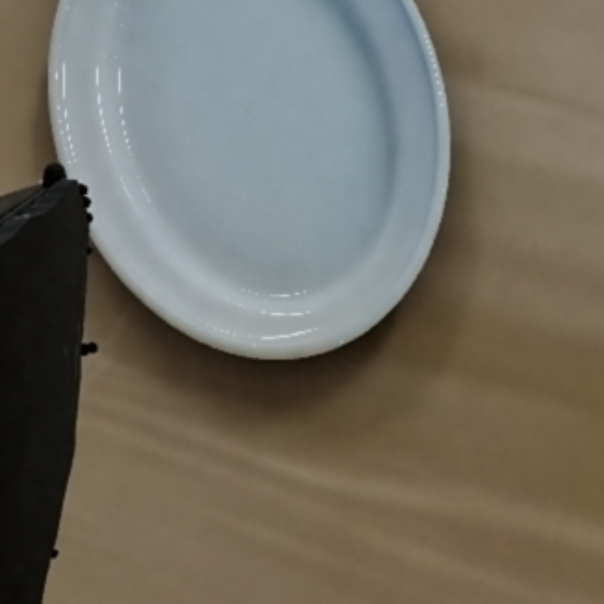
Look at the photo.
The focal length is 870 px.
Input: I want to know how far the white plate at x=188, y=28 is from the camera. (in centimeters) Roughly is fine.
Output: 31 centimeters.
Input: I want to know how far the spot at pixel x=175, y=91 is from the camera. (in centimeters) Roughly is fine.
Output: 30 centimeters.
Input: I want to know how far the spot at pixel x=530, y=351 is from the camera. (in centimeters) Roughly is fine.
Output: 26 centimeters.
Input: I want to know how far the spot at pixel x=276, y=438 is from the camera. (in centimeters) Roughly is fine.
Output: 27 centimeters.
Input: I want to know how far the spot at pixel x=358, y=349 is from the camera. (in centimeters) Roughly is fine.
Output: 27 centimeters.
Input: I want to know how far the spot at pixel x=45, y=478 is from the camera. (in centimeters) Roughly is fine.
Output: 9 centimeters.
